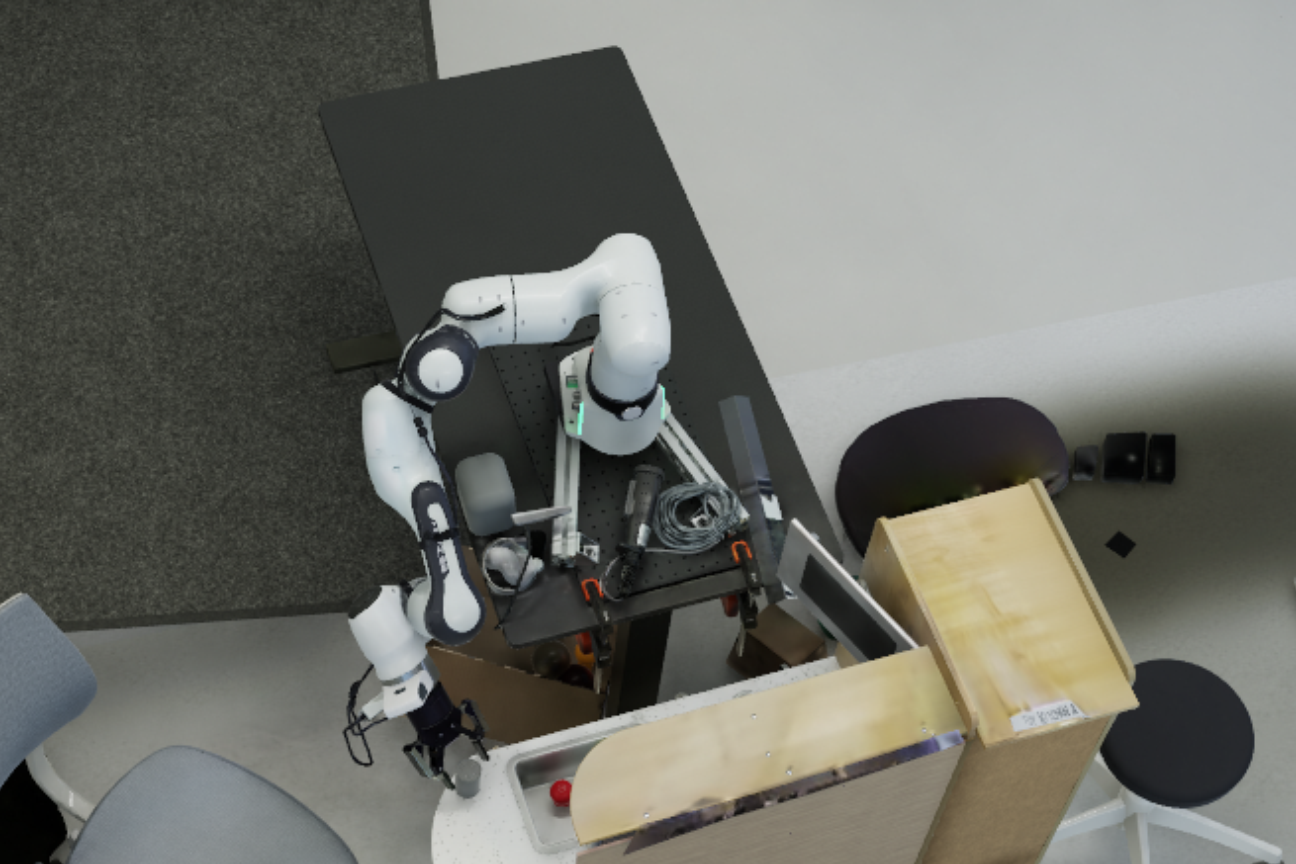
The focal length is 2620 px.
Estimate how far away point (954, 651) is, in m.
4.056
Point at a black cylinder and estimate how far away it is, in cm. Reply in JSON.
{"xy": [644, 491], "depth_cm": 444.3}
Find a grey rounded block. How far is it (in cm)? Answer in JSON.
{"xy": [481, 489], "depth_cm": 434.8}
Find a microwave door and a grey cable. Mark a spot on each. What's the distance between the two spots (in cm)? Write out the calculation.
Microwave door: pixel (808, 578), depth ~ 423.8 cm
Grey cable: pixel (713, 532), depth ~ 443.0 cm
Offset in the image plane ~ 17.0 cm
Depth offset = 443.0 - 423.8 = 19.2 cm
Total distance = sqrt(offset in the image plane**2 + depth offset**2) = sqrt(17.0**2 + 19.2**2) = 25.6 cm
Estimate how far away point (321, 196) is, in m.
5.653
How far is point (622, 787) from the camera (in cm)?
387.8
